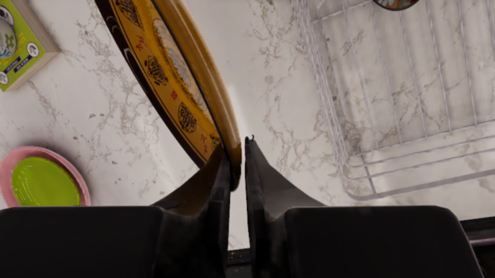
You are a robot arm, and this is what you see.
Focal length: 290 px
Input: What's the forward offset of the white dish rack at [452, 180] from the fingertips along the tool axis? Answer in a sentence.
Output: Projected onto the approach axis, the distance from the fingertips to the white dish rack comes to 4.8 cm.
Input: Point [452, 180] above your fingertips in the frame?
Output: No.
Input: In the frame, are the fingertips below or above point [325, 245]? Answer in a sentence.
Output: The fingertips appear above point [325, 245] in the frame.
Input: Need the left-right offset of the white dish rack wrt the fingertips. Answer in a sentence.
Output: Measured sideways from the fingers, the position of the white dish rack is 22.4 cm to the right.
